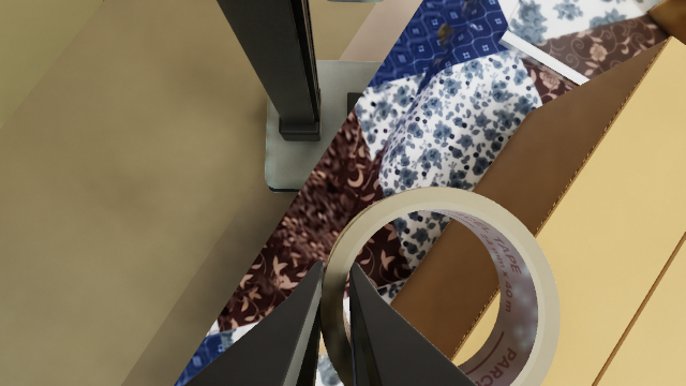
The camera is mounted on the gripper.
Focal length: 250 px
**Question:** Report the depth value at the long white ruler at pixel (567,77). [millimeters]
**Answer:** about 297mm

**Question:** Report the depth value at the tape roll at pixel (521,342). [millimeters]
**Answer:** about 102mm

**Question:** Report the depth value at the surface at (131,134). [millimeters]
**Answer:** about 1042mm

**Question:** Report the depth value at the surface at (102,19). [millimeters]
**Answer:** about 1083mm

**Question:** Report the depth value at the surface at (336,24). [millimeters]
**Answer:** about 1119mm

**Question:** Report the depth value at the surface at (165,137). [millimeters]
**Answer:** about 1046mm

